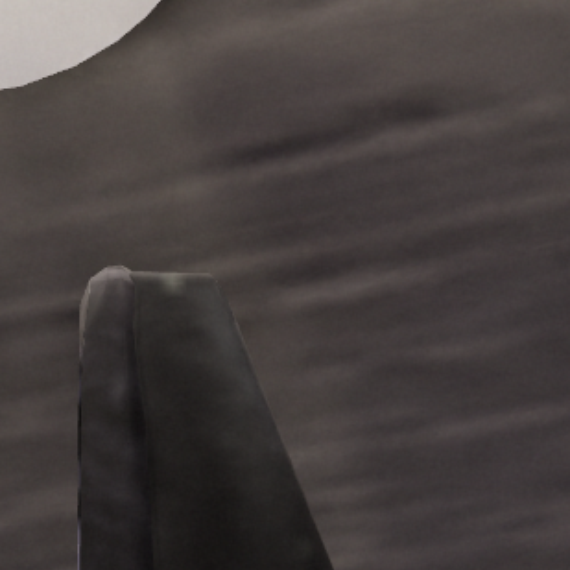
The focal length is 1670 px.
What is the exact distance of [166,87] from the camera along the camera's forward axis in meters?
0.105

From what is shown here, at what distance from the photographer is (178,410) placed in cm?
6.3

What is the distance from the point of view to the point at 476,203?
4.43 inches

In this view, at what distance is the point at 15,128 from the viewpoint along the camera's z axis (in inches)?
4.16

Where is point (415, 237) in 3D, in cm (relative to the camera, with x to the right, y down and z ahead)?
(0.9, -0.3, 11.4)

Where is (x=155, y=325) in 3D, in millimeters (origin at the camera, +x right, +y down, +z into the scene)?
(-5, 2, 69)

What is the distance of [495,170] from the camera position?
0.111m

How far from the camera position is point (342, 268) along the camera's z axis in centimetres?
11.5

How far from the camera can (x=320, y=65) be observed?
104 mm

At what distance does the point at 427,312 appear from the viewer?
0.389 ft

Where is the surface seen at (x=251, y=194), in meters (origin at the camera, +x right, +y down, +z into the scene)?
(-0.002, -0.006, 0.111)

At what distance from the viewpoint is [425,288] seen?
0.117m
